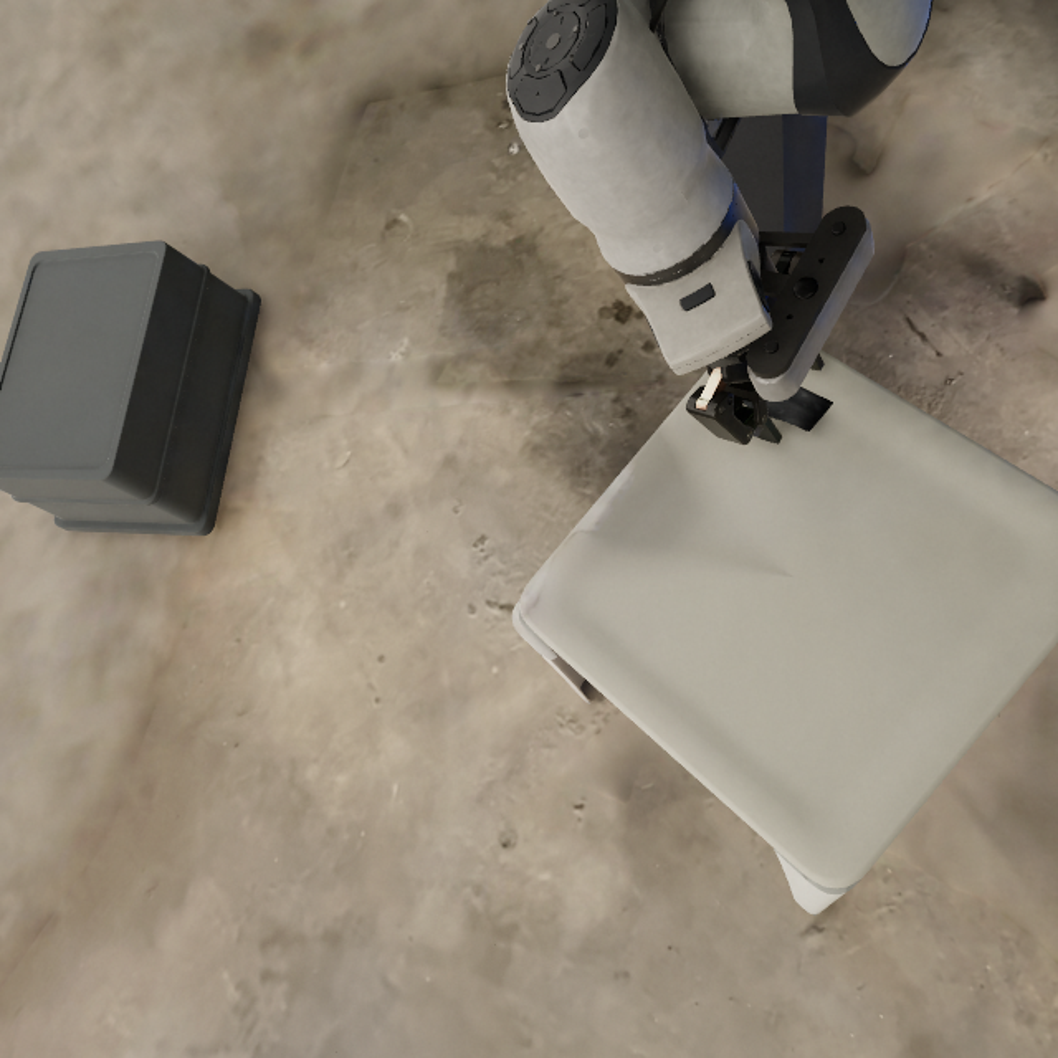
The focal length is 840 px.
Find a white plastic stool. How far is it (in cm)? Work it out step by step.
Position in the image: (800, 653)
Endpoints: (637, 453), (976, 739)
Size in pixels = sqrt((976 - 637)^2 + (739 - 453)^2) = 444 px
Physical size ≈ 32.7 cm
Distance from the camera = focal length * physical size / size in pixels = 840 * 32.7 / 444 = 61.9 cm
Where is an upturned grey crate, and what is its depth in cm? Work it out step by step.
Position in the image: (80, 364)
Endpoints: (89, 531), (149, 241)
Size in pixels = sqrt((149 - 89)^2 + (531 - 241)^2) = 296 px
Physical size ≈ 47.6 cm
Distance from the camera = focal length * physical size / size in pixels = 840 * 47.6 / 296 = 135.1 cm
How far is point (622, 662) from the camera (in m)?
0.667
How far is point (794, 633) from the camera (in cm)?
63.7
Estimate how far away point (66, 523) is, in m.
1.391
